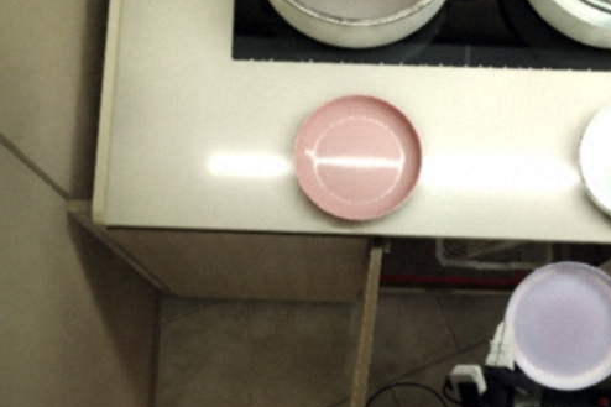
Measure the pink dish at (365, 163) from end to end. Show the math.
Physical size ≈ 19.4 cm
Edges: (313, 111), (403, 201)
Apparent size = sqrt((403 - 313)^2 + (201 - 111)^2) = 127 px
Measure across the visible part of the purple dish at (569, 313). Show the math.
Physical size ≈ 19.4 cm
Edges: (551, 265), (587, 387)
Apparent size = sqrt((587 - 551)^2 + (387 - 265)^2) = 127 px
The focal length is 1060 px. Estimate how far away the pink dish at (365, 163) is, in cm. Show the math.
Distance = focal length * physical size / apparent size = 1060 * 19.4 / 127 = 161.9 cm
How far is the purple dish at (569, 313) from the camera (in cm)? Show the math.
Distance = focal length * physical size / apparent size = 1060 * 19.4 / 127 = 161.9 cm
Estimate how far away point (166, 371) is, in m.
2.43
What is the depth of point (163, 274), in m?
2.07
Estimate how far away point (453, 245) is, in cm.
224.9
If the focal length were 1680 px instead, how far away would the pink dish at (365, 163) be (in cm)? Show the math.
Distance = focal length * physical size / apparent size = 1680 * 19.4 / 127 = 256.6 cm
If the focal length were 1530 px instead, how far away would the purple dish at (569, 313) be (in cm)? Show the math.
Distance = focal length * physical size / apparent size = 1530 * 19.4 / 127 = 233.7 cm
